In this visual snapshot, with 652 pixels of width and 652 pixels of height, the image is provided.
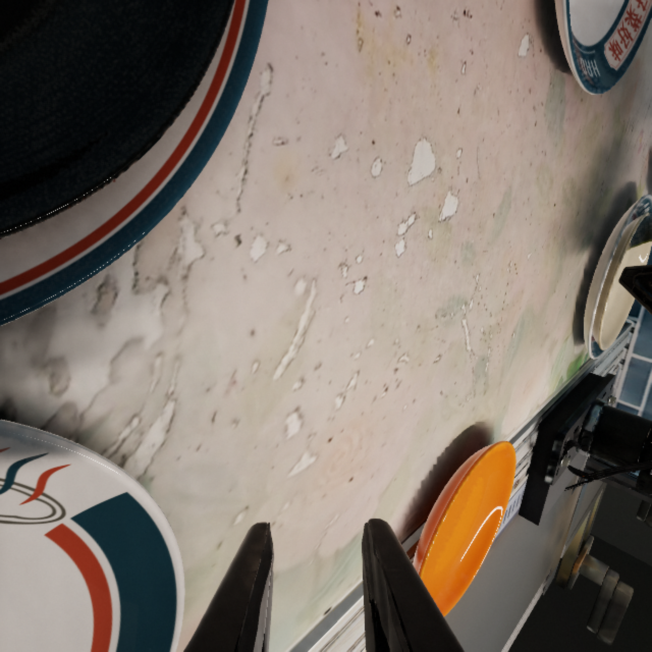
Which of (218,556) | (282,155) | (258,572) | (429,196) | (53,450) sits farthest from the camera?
(429,196)

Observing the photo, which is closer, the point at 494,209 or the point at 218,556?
the point at 218,556

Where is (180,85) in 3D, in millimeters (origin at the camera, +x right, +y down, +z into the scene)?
(-29, -48, 90)

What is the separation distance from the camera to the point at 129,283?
0.121 metres

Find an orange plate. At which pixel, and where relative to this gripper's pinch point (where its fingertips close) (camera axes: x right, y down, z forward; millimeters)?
[479, 508], offset (138, 115, 304)

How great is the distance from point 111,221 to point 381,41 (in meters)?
0.122

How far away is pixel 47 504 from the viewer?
0.111m

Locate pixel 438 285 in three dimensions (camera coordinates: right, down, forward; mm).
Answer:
(60, -22, 241)

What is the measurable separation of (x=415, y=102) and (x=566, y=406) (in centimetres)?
46.6

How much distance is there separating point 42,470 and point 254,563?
0.191 ft

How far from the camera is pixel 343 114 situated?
15.8 cm

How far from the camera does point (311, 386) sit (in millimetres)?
189

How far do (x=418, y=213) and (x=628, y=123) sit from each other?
32.8 centimetres

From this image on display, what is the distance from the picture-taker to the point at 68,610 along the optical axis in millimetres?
129

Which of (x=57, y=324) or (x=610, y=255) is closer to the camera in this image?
(x=57, y=324)

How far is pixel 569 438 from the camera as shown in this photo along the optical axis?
1.619ft

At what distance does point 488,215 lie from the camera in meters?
0.259

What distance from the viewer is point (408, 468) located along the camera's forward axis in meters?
0.284
